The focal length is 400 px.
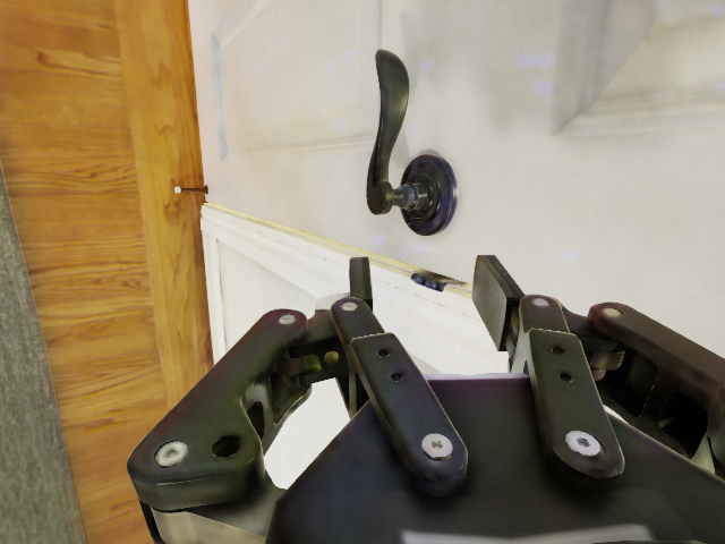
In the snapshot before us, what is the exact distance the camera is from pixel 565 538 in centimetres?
6.1

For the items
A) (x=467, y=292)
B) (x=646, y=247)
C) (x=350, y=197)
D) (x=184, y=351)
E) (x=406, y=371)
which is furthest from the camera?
(x=184, y=351)

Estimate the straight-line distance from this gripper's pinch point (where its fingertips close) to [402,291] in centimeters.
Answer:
19.2

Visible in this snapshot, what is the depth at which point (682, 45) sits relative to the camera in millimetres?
181

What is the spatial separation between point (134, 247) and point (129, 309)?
166 millimetres

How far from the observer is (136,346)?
3.522ft

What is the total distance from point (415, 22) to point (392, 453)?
1.100 feet

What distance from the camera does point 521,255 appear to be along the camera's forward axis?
10.23 inches

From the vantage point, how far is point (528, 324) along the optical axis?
0.109 m

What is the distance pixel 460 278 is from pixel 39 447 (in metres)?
1.200

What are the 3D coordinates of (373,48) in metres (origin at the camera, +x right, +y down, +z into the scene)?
(0.010, -0.213, 0.380)

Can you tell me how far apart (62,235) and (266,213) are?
0.606 metres

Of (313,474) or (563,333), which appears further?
(563,333)

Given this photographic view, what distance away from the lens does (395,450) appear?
2.93 inches

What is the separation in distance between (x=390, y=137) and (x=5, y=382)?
3.710 ft

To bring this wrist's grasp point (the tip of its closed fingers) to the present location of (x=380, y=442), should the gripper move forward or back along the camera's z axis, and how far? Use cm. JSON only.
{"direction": "back", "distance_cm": 9.0}

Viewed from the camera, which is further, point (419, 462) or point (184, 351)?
point (184, 351)

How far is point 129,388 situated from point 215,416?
120.7cm

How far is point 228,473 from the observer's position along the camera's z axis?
2.77 inches

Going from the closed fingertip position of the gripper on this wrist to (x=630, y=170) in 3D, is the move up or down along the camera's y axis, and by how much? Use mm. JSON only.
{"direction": "up", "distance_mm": 53}

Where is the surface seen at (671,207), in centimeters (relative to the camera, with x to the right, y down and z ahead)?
(14.5, -3.0, 18.8)

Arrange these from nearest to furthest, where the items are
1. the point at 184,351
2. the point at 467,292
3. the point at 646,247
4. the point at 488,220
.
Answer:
the point at 646,247
the point at 488,220
the point at 467,292
the point at 184,351

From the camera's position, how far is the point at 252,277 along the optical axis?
786 mm

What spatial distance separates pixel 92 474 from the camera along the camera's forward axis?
108.1 centimetres

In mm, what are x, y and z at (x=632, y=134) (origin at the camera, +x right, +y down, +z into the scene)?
(134, -68, 197)

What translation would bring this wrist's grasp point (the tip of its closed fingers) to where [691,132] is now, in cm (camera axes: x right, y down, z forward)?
(12.2, -6.4, 0.9)

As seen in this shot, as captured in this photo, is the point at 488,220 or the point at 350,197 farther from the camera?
the point at 350,197
